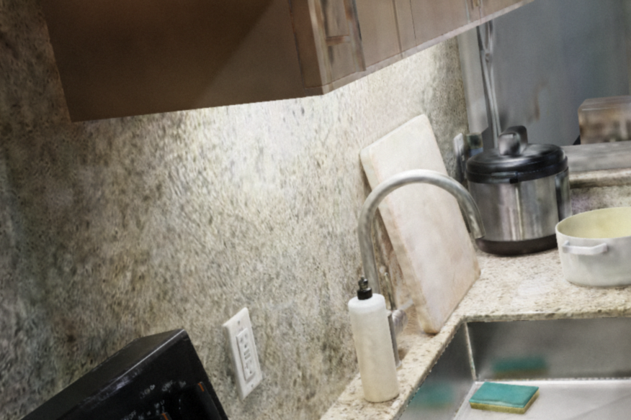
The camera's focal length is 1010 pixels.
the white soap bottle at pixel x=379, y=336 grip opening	0.06 m
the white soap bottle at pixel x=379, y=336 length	0.18 m
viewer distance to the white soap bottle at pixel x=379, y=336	1.66 m
